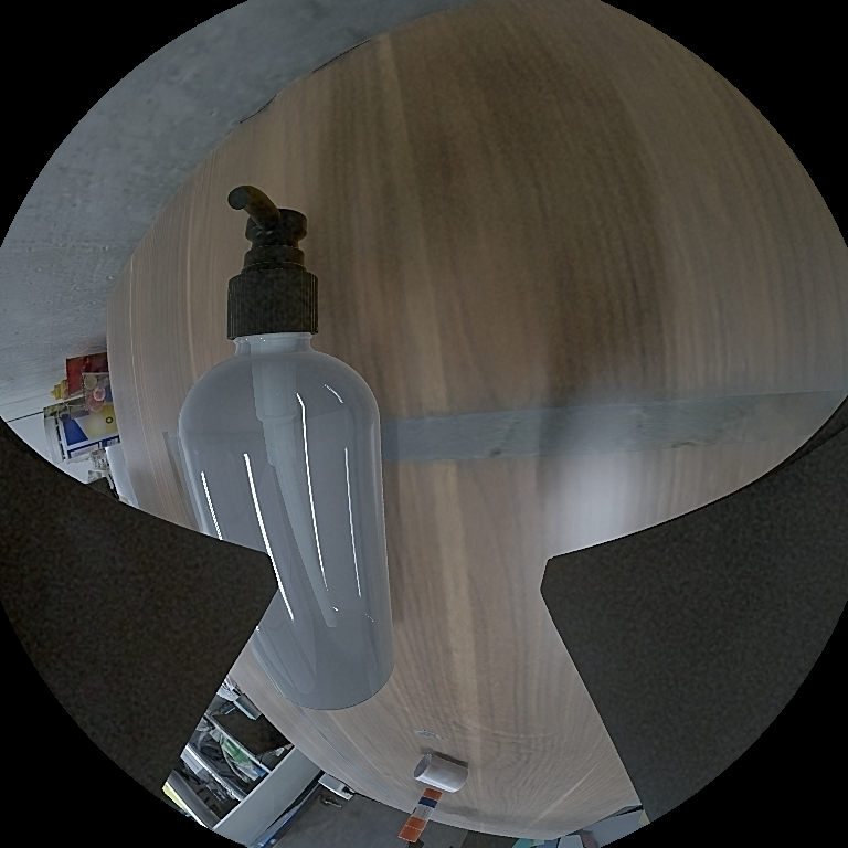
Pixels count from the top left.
Prompt: Do we move right or left to line up with the white bottle cap at 448,774? Format: JSON
Response: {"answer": "right"}

Prompt: Gripper needs to go left or right to reach the point at 596,380? Format: JSON
Response: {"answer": "right"}

Prompt: What 3D move, in the hand's own frame, puts the fingertips on the point at 617,377, in centimeters? Format: JSON Count left and down and forward as positive.
Response: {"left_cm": -7, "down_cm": -5, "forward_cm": 3}

Prompt: sideways move needed to align with the point at 195,329, in centimeters? Format: JSON Use signs: + is left.
Response: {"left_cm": 15}

Prompt: What is the projected distance from the fingertips to the white bottle cap at 448,774 along the approach direction, in centimeters? Format: JSON
Response: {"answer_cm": 2}

Prompt: In the tool frame, where vertically is the white bottle cap at 448,774 compared with the gripper's line of pointing, in centimeters? Format: JSON Count down as positive.
Response: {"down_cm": 31}

Prompt: Is the gripper going to be short of the point at 195,329 even after moving 7 cm in the direction it points? Format: JSON
Response: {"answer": true}

